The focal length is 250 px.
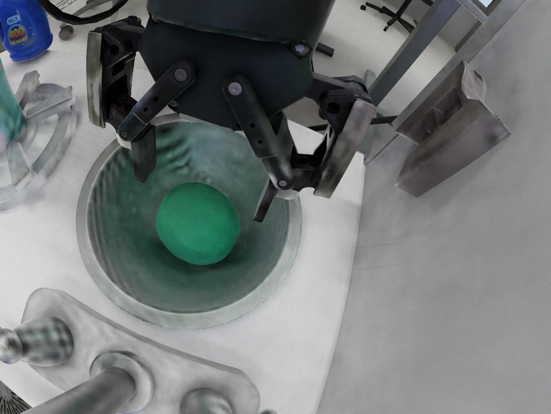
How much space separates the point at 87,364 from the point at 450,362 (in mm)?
179

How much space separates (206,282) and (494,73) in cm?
24.2

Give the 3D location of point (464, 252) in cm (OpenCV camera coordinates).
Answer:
(8.1, 2.0, 8.6)

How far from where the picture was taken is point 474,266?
0.255 feet

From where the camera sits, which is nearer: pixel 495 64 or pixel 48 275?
pixel 495 64

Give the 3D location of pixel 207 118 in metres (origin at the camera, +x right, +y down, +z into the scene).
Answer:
(-0.033, -0.043, 0.114)

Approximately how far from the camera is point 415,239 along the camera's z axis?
0.123 meters

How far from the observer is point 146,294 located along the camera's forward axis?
15.1 centimetres

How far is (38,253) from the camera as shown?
0.386 feet

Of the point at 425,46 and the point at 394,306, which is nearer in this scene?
the point at 394,306

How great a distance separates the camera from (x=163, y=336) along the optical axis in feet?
0.420

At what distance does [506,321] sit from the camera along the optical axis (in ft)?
0.174

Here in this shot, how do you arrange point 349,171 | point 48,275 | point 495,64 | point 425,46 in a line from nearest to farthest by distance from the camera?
point 495,64
point 48,275
point 349,171
point 425,46

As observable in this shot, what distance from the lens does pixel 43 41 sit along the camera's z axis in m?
0.161

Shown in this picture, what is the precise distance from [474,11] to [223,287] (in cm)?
85.6

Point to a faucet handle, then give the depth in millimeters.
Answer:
(32, 339), 66 millimeters

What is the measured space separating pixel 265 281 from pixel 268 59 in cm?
12.6

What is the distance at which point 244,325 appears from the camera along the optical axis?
0.145 m
